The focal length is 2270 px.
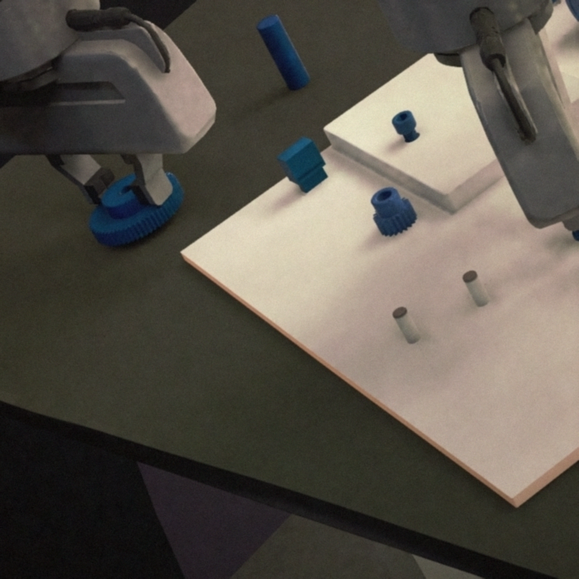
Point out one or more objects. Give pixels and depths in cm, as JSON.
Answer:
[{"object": "blue small block", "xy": [302, 158], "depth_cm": 131.4}, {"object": "blue round disc", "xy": [106, 218], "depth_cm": 140.0}, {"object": "blue rod", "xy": [274, 36], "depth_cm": 143.4}, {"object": "blue toothed cylinder", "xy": [396, 216], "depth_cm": 123.5}, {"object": "tiny blue fastener", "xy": [406, 119], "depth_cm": 127.9}]

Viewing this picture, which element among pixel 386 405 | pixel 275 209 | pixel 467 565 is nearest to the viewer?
pixel 467 565

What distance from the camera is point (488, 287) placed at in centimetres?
115.5

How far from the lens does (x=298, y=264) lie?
1.26 metres

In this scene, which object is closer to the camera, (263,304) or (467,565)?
(467,565)

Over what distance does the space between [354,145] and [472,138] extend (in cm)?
8.5

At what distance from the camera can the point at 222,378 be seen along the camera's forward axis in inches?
47.90

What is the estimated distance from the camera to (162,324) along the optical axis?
1293 millimetres

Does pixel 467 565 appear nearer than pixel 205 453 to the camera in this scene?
Yes

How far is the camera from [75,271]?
1.40 m

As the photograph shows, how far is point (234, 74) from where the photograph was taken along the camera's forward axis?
151.9 cm

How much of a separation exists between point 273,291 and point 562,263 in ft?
0.60

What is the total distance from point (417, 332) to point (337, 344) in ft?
0.17

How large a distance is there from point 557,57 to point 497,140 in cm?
31.5

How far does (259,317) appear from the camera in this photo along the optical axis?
124.9 cm

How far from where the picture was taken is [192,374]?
4.048ft

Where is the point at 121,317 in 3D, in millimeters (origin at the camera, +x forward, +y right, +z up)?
(1322, -98, -16)

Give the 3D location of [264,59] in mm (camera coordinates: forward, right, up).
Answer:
(1516, -17, 153)
